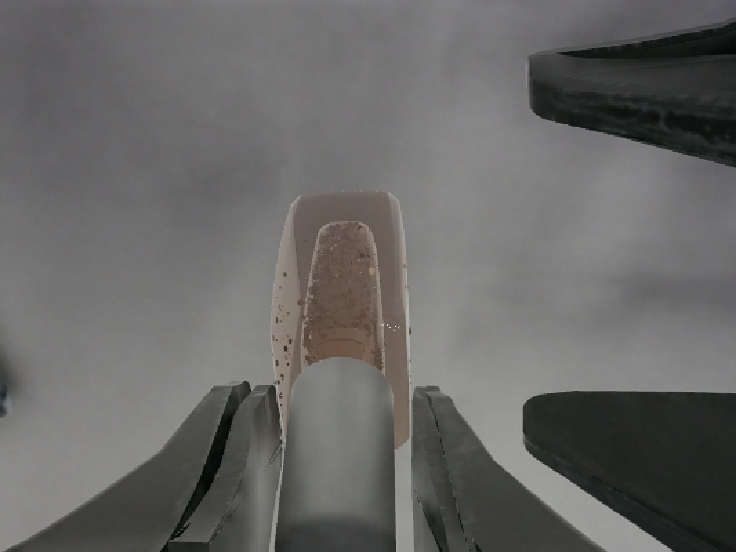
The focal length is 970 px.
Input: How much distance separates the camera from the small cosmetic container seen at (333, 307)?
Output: 13.6 centimetres
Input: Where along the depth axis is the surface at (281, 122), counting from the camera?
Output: 19.7 centimetres
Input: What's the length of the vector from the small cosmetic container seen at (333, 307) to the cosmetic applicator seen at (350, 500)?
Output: 3.2 centimetres
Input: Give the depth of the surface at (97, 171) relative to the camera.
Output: 20.3 centimetres
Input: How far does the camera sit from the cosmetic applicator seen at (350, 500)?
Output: 11.4 centimetres
